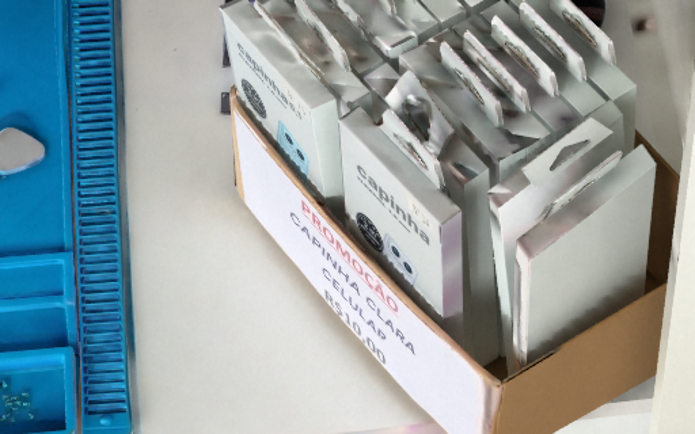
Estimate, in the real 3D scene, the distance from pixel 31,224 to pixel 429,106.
~1.0 ft
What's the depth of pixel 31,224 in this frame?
Somewhere near 5.1 ft.
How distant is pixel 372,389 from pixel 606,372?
Somewhere around 0.4 ft.
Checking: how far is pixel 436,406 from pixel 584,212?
0.6 ft
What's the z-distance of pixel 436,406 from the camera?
Maybe 4.7 ft.
